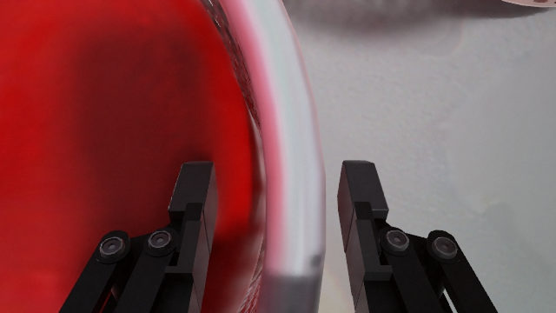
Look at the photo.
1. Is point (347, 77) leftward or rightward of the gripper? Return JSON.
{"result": "right"}
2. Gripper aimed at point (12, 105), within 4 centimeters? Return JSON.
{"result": false}
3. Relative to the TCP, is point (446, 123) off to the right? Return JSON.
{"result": true}
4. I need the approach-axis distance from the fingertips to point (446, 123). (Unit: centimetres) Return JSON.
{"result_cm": 19.9}
